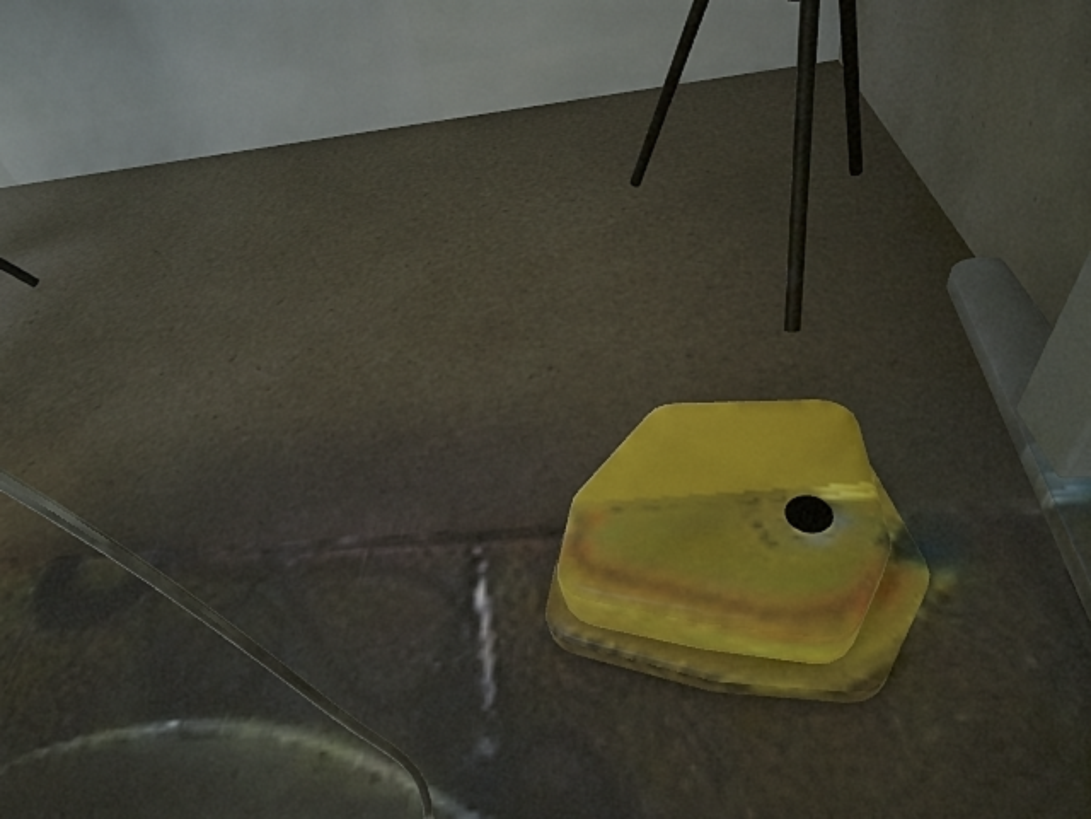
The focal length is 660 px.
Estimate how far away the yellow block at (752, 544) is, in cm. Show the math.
Actual span ≈ 27.3 cm
Edge pixels: (566, 529), (923, 558)
Apparent span = √((923 − 566)² + (558 − 529)²) = 358 px
Distance from the camera = focal length × actual span / apparent span = 660 × 27.3 / 358 = 50.3 cm
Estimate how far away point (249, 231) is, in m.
1.161
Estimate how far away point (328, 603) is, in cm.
59.7
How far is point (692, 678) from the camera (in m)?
0.475
